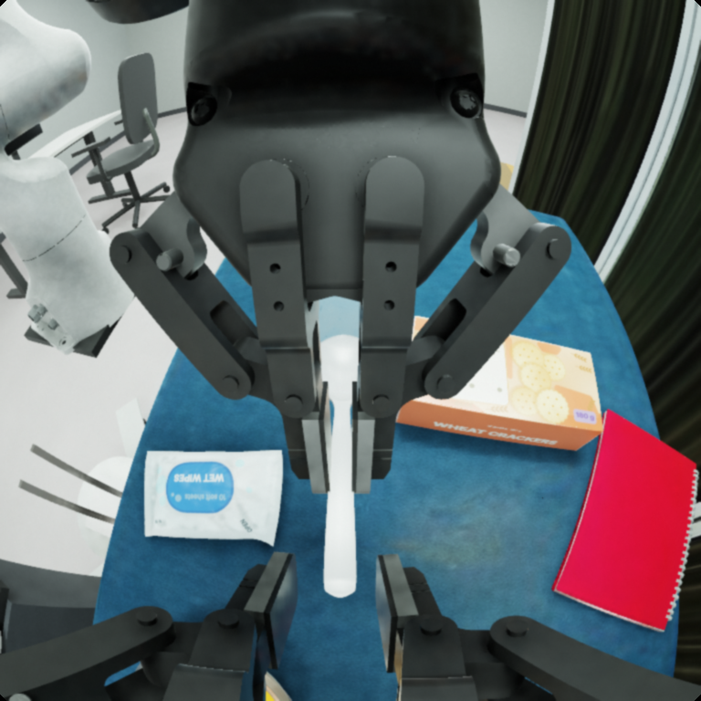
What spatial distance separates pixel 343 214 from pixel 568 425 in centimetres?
28.2

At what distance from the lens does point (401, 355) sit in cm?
8.8

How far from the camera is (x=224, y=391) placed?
9.3cm

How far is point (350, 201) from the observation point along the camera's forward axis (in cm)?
7.2

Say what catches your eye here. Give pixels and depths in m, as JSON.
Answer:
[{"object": "red spiral notebook", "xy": [617, 528], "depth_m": 0.224}]

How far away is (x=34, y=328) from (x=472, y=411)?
626mm

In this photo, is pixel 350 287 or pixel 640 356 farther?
pixel 640 356

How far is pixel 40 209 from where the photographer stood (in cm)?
23.5

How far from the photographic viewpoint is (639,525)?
0.221 meters

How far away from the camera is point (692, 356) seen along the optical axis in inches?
12.79

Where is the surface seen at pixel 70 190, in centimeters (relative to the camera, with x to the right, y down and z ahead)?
(-32.9, -18.9, 27.0)

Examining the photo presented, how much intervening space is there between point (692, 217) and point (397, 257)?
59.5 centimetres

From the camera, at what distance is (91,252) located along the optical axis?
0.326m

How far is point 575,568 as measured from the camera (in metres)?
0.210

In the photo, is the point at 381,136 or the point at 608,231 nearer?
the point at 381,136

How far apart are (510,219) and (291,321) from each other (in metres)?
0.063

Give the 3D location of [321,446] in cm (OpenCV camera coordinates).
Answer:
(-0.9, 3.0, 10.4)
